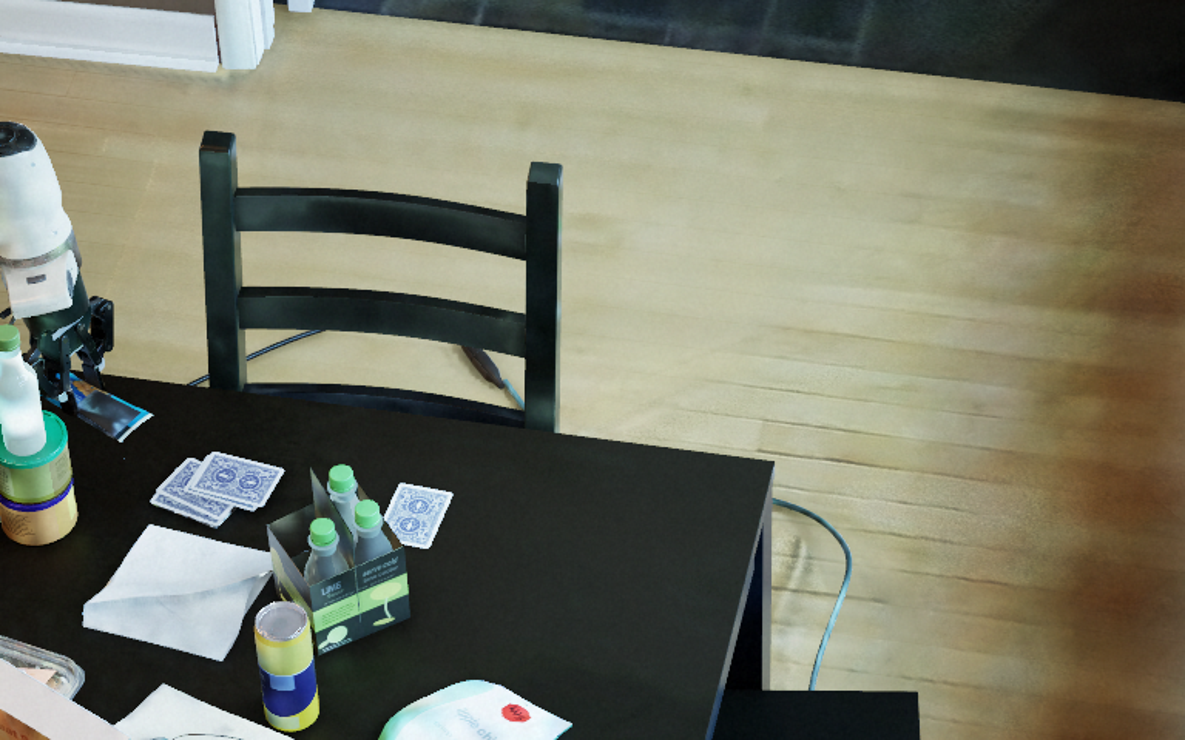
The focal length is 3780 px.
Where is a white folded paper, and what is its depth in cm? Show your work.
Location: (205, 618)
Endpoints: (114, 574), (249, 607)
Apparent size = sqrt((249 - 114)^2 + (607 - 574)^2) = 139 px
Actual size ≈ 15.5 cm
Depth = focal length * actual size / apparent size = 3780 * 15.5 / 139 = 421.5 cm
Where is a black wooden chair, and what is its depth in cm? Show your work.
Location: (330, 310)
Endpoints: (203, 264), (561, 298)
Apparent size = sqrt((561 - 203)^2 + (298 - 264)^2) = 360 px
Actual size ≈ 40.6 cm
Depth = focal length * actual size / apparent size = 3780 * 40.6 / 360 = 426.3 cm
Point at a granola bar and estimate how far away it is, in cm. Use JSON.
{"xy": [104, 409], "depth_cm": 416.4}
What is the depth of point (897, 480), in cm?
521.8
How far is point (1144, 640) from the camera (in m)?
4.99
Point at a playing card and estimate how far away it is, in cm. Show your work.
Location: (239, 481)
Endpoints: (200, 470), (274, 488)
Apparent size = sqrt((274 - 200)^2 + (488 - 470)^2) = 76 px
Actual size ≈ 8.9 cm
Depth = focal length * actual size / apparent size = 3780 * 8.9 / 76 = 442.7 cm
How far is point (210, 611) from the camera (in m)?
4.04
